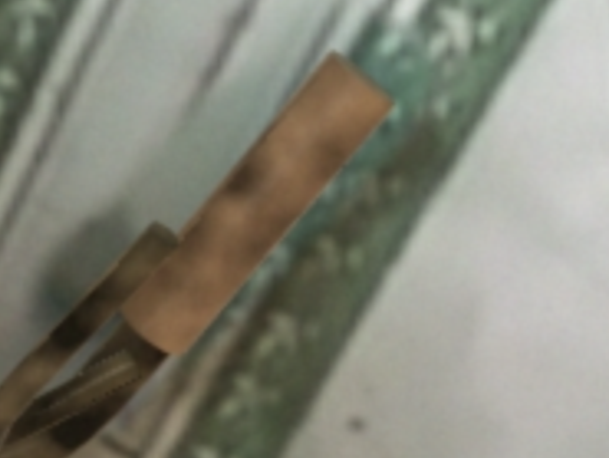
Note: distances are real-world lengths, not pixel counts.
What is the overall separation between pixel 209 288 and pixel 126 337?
32 mm

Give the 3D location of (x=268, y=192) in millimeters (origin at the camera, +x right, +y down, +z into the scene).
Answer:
(-11, -11, 451)

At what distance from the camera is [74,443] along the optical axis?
1.586 ft

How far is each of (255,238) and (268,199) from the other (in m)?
0.013

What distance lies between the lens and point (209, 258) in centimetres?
45.7

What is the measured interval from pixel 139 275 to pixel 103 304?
14mm

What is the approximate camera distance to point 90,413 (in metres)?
0.478

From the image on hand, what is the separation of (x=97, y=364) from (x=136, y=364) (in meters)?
0.013

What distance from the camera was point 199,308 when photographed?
18.21 inches

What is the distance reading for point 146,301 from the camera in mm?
464

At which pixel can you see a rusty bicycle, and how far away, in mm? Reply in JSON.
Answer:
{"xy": [232, 235], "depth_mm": 455}

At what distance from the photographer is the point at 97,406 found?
47.7 cm

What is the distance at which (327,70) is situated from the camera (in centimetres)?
44.6

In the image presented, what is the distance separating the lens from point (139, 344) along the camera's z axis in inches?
18.45

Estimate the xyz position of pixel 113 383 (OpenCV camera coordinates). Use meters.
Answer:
(-0.057, 0.047, 0.458)
